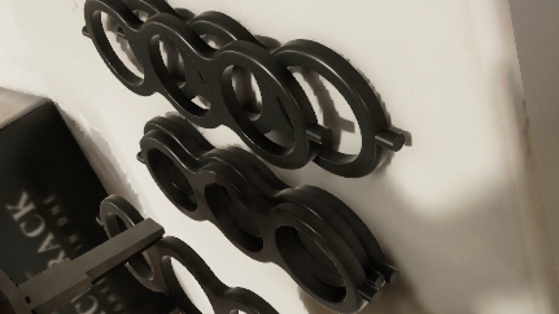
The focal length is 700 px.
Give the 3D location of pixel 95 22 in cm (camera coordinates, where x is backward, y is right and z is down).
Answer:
(-37.1, -9.9, -7.3)

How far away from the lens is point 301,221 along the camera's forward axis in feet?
1.002

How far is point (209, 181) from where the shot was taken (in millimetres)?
356

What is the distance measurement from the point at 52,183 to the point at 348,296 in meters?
0.339

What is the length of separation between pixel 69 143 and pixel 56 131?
15 millimetres

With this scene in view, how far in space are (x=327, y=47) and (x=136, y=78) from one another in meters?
0.159

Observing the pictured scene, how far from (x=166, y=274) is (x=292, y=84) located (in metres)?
0.149

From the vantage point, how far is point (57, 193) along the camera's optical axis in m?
0.573

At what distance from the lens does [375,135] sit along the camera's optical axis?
25.2 centimetres

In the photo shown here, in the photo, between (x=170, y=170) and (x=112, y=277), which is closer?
(x=170, y=170)

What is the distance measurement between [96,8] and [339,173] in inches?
6.25

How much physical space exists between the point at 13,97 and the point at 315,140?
0.430 m

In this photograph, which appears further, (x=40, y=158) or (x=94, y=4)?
(x=40, y=158)

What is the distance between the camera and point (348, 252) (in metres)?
0.300

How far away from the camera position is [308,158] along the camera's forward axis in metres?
0.285

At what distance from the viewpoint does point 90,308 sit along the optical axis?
0.609 m

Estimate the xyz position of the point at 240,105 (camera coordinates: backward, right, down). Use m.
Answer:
(-0.313, -0.018, -0.023)

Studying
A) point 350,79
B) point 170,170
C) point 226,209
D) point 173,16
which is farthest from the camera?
point 170,170

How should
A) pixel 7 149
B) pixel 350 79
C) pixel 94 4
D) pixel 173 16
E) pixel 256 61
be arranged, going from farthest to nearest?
1. pixel 7 149
2. pixel 94 4
3. pixel 173 16
4. pixel 256 61
5. pixel 350 79

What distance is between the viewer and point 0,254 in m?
0.553

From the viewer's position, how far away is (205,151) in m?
0.371

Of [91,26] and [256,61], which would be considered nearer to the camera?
[256,61]

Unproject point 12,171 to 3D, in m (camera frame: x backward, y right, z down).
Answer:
(-0.546, -0.213, 0.012)
